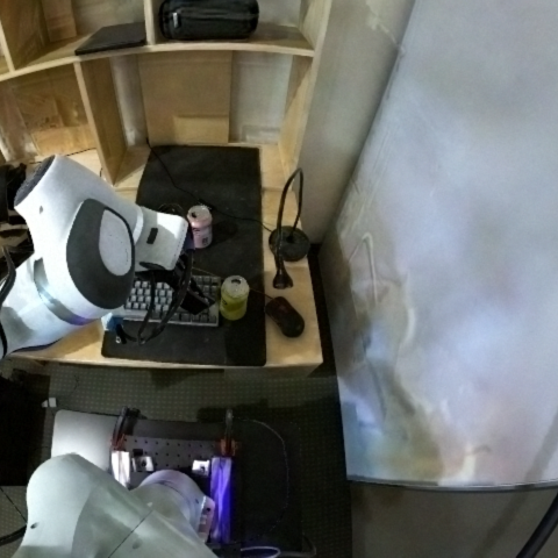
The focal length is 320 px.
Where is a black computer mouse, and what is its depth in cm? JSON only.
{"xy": [290, 316], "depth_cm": 75.5}
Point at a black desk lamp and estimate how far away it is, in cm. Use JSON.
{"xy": [291, 249], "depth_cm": 87.9}
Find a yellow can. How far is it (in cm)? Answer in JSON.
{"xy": [237, 286], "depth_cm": 69.2}
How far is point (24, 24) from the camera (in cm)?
53.1
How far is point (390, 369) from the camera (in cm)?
97.9
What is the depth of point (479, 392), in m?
0.545
